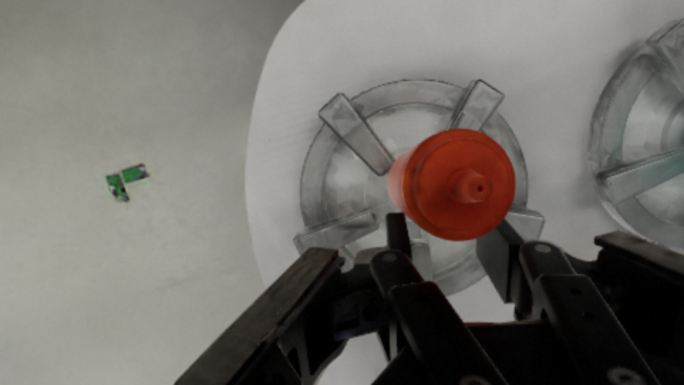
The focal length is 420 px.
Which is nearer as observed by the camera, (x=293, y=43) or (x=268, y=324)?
(x=268, y=324)

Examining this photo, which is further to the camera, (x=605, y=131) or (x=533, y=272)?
(x=605, y=131)

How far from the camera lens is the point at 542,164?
0.240 meters

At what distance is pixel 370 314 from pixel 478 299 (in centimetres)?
16.2

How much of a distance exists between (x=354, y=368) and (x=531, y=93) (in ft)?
0.670

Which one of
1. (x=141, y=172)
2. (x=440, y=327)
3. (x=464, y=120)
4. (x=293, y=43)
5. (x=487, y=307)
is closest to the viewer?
(x=440, y=327)

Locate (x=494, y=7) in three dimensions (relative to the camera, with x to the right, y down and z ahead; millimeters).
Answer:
(82, -99, 225)

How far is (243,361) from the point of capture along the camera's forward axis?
0.080 metres

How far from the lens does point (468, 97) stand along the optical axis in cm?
21.1

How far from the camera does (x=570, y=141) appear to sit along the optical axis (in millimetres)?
237

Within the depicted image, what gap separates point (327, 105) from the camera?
215 mm

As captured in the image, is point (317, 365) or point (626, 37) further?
point (626, 37)

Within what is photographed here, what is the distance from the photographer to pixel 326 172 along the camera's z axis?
242 mm

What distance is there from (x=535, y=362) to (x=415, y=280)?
36mm

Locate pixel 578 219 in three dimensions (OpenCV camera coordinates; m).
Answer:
(0.143, 0.017, 0.246)

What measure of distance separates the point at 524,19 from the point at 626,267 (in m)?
0.165

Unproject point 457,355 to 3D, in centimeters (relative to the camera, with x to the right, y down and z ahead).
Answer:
(2.2, 3.1, 7.7)

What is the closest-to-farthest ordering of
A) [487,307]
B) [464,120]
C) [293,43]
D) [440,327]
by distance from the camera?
[440,327] < [464,120] < [293,43] < [487,307]

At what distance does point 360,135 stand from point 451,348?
5.99 inches

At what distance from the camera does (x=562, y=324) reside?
84 mm

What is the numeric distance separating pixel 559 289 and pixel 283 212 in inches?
7.20

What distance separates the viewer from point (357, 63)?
235 mm

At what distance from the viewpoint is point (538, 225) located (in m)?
0.221
